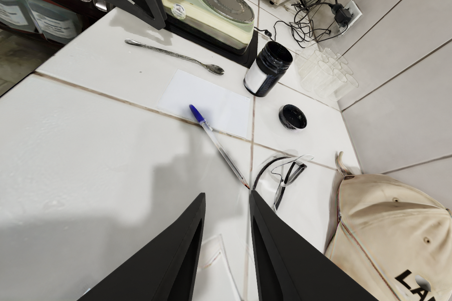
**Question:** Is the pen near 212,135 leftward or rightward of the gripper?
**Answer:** Left

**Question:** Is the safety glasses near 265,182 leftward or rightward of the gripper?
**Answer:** Right

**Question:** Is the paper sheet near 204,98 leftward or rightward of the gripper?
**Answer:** Left

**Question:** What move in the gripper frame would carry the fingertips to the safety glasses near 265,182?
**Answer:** Right 49 mm, down 77 mm, forward 107 mm

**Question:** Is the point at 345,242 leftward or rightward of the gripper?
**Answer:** Right

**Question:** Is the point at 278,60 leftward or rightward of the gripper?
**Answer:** Right

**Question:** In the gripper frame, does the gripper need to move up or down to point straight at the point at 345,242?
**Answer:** Down

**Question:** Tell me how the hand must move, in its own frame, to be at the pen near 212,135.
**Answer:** Left 28 mm, down 21 mm, forward 149 mm

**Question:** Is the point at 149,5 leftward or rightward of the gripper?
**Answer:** Left

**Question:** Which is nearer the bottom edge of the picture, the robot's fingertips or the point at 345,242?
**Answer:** The point at 345,242

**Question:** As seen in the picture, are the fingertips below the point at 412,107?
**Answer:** Yes

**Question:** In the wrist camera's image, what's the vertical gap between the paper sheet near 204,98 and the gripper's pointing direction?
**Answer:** Up 24 mm

